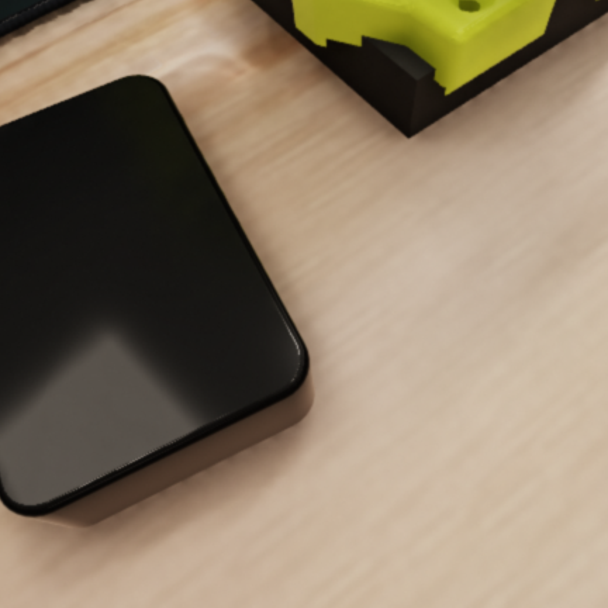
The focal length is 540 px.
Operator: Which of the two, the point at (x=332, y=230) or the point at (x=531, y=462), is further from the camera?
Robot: the point at (x=332, y=230)
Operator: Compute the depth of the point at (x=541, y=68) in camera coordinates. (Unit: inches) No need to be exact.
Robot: 6 inches
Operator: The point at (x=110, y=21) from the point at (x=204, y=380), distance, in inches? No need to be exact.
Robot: 5 inches
